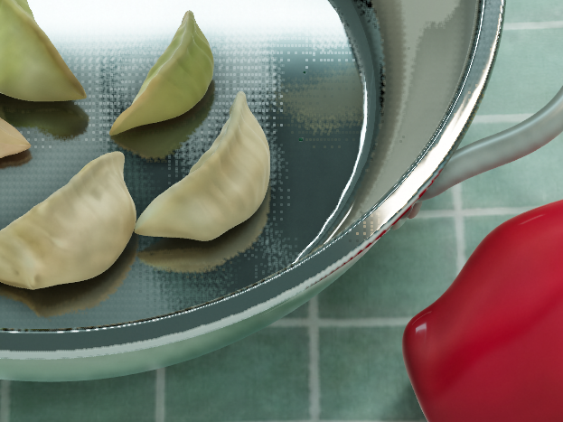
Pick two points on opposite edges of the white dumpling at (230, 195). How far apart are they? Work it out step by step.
Real span ≈ 2.6 cm
Endpoints: (193, 165), (253, 213)
Span in the image = √((253 − 193)² + (213 − 165)²) = 77 px
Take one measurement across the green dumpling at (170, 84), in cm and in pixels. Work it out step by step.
Real span ≈ 1.9 cm
Endpoints: (149, 71), (197, 102)
Span in the image = √((197 − 149)² + (102 − 71)²) = 57 px
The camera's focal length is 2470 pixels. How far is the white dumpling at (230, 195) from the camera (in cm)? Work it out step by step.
Depth = focal length × real span / span in the image = 2470 × 2.6 / 77 = 83.4 cm
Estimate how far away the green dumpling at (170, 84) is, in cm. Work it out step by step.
Depth = focal length × real span / span in the image = 2470 × 1.9 / 57 = 82.3 cm
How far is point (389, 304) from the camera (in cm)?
77.5
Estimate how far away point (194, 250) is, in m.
0.78
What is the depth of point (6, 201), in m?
0.79
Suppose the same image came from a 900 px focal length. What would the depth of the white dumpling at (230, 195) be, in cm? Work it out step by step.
Depth = focal length × real span / span in the image = 900 × 2.6 / 77 = 30.4 cm
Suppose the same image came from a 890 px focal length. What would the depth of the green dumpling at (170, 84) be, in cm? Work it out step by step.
Depth = focal length × real span / span in the image = 890 × 1.9 / 57 = 29.7 cm
